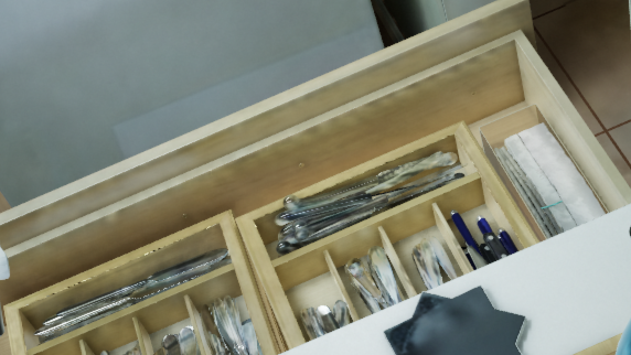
how far away is the long metal utensil at [59, 325] from pixel [381, 297]
[m] Number only.
=> 0.40
How far off is pixel [54, 13] from whoever took this picture, in m? Number only.
=> 2.06
Give the depth of the long metal utensil at [59, 325] relative to the camera. [m] Number only.
=> 1.54
Does pixel [142, 316] fall at a range of less than 0.7 m from the camera? (yes/no)
=> no
From this vantage point, how far off is pixel [108, 89], in m? Number only.
=> 2.21
What's the distance to pixel [381, 297] from the camera position, in m? Number only.
=> 1.44
the depth at pixel [360, 268], in m? Number only.
=> 1.48
